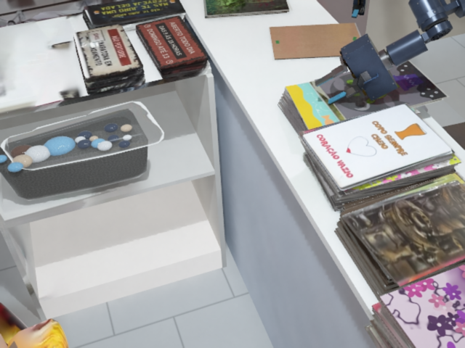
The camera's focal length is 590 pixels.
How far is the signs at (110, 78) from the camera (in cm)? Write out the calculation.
Actual span ≈ 17.9 cm
Edge pixels: (85, 81), (144, 74)
Span in pixels = √((144 − 85)² + (81 − 74)²) = 59 px
Distance from the camera = focal length × actual span / span in pixels = 590 × 17.9 / 59 = 179.0 cm
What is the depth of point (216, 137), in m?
2.041
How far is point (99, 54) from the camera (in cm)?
186.4
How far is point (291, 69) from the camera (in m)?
1.796
